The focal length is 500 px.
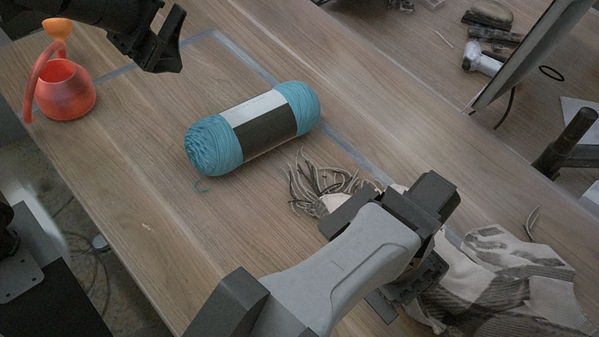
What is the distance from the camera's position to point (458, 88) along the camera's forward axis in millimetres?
1240

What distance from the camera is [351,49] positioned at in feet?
3.886

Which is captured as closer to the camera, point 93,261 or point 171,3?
point 171,3

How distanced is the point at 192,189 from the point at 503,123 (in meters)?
0.741

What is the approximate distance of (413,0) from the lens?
4.745 feet

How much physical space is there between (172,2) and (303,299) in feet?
3.481

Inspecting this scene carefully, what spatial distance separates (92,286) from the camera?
167.5 centimetres

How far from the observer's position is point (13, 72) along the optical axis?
1.048 metres

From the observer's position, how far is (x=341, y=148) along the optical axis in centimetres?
99.9

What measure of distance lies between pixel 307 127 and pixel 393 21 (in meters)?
0.583

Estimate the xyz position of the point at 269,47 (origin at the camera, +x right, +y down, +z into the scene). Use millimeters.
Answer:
(-69, -281, 1164)

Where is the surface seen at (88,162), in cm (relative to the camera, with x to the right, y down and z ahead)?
(-39.1, -1.0, 92.8)

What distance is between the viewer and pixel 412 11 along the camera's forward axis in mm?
1401

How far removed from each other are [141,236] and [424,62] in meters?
0.829

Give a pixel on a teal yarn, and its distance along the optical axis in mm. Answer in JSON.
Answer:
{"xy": [254, 128], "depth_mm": 896}

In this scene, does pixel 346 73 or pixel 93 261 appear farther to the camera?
pixel 93 261

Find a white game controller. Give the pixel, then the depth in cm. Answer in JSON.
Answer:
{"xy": [491, 66], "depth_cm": 124.4}

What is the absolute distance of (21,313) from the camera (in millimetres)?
842

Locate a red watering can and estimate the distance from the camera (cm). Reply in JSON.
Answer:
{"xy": [58, 97], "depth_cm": 93.3}

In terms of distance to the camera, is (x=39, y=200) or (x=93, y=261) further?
(x=39, y=200)
